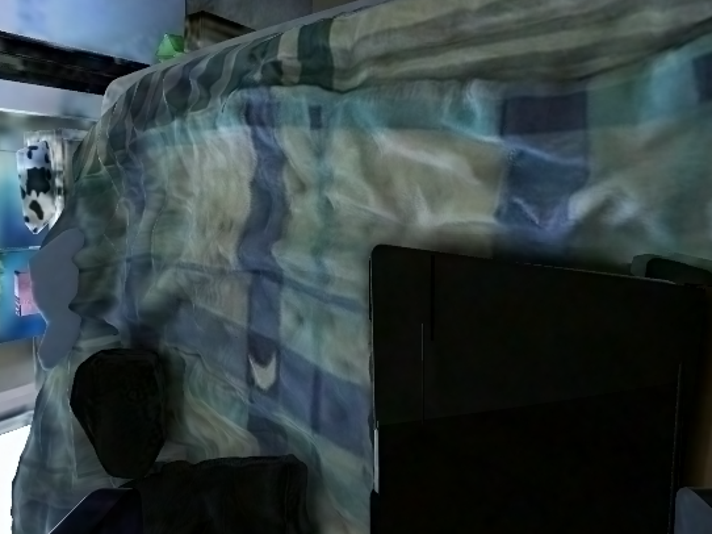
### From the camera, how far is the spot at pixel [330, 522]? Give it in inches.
18.4 inches.

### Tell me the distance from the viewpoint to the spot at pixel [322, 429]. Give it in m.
0.443 meters.

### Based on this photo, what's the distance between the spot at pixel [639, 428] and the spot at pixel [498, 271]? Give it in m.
0.120 meters.

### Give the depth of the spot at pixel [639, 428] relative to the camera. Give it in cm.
23.8 centimeters.

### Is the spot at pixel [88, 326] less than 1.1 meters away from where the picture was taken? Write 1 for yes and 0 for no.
1

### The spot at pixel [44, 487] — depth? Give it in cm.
78.9 centimeters.

